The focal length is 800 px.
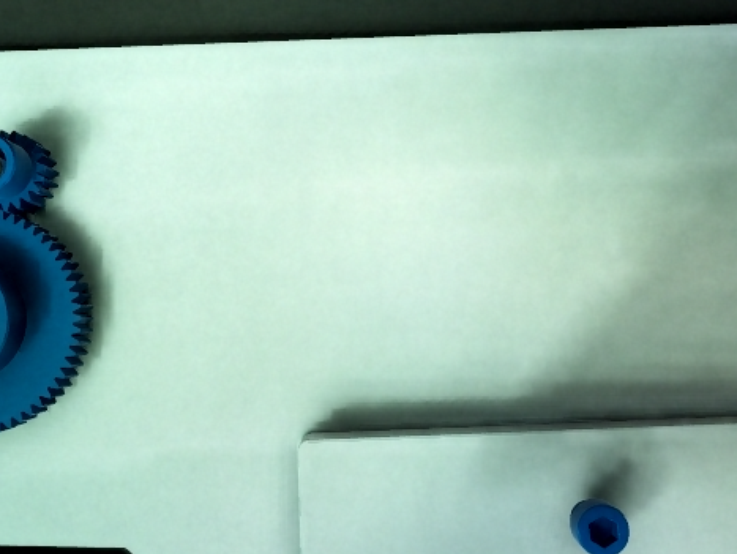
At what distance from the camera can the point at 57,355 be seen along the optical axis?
0.213 m

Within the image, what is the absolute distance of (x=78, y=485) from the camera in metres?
0.220

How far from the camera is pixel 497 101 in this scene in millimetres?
227

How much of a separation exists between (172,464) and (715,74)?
7.44 inches

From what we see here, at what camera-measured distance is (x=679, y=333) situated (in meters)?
0.223

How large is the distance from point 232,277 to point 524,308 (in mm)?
83

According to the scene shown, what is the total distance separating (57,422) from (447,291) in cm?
11.5

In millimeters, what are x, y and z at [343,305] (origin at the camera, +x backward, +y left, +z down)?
(-223, 7, 8)

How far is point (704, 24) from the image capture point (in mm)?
236

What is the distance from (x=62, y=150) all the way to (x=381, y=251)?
9.5cm

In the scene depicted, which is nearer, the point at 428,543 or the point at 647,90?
the point at 428,543

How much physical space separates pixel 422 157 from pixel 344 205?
0.086ft

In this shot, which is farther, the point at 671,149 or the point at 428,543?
the point at 671,149

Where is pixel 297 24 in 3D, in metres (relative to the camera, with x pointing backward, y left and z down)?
(-0.236, 0.021, -0.075)

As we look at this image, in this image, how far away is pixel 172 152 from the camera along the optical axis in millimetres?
227

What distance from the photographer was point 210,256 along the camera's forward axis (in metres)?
0.224

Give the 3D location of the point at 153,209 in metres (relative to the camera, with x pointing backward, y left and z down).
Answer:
(-0.225, 0.061, -0.019)

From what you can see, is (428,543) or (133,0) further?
(133,0)

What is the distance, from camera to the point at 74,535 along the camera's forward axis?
21.9 centimetres

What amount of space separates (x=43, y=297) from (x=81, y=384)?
0.027 m

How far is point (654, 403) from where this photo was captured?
22.1 centimetres
